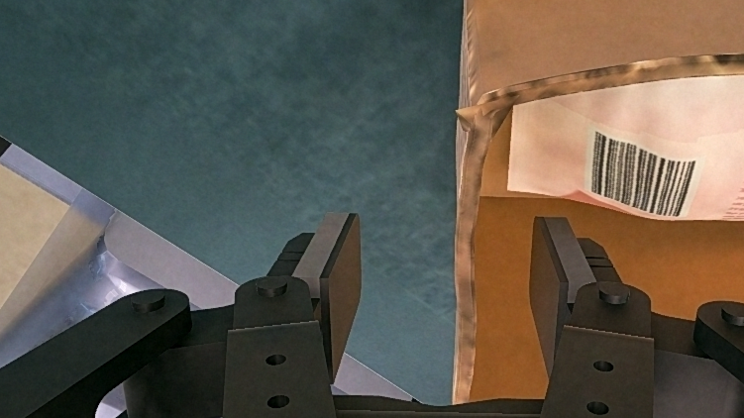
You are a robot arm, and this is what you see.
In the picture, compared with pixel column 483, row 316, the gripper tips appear higher.
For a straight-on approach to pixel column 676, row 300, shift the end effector 83 millimetres right and 53 millimetres down.
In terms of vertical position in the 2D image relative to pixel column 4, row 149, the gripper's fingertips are further down.
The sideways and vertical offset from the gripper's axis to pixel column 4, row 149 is 253 millimetres left and 38 millimetres down.
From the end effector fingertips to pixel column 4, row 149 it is 349 millimetres.
